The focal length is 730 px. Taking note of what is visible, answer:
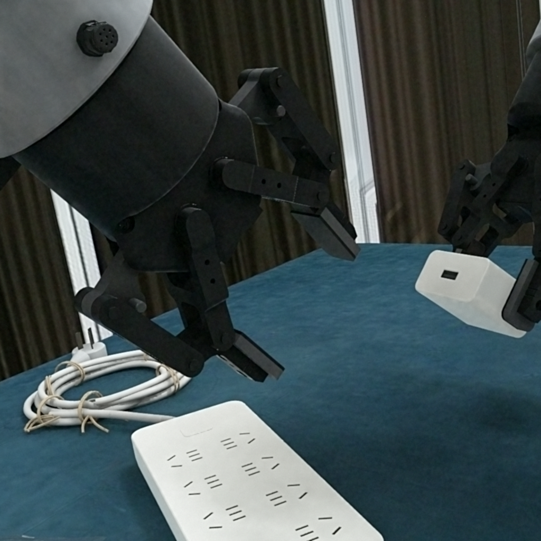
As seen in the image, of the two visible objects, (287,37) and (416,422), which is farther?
(287,37)

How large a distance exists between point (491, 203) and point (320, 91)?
972 mm

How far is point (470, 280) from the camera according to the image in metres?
0.415

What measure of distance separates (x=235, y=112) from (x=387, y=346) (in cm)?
45.6

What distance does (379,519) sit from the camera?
44.6 cm

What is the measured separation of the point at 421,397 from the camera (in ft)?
1.972

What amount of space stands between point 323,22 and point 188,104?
3.855 feet

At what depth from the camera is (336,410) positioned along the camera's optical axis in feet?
1.979

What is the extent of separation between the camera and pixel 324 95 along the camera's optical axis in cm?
139.2

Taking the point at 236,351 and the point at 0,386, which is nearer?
the point at 236,351

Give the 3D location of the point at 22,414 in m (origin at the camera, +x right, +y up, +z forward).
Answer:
(-0.238, -0.138, 0.703)

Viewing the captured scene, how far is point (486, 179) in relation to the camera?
49.5 cm

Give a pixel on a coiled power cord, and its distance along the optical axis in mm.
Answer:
(78, 370), 756 mm

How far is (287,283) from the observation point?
40.27 inches

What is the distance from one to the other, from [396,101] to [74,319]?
2.439 ft

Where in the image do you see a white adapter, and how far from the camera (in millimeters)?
(465,285), 416 millimeters

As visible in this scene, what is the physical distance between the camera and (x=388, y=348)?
0.719m

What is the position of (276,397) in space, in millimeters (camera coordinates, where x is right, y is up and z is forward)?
(5, -112, 649)

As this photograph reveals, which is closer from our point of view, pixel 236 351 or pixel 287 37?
pixel 236 351
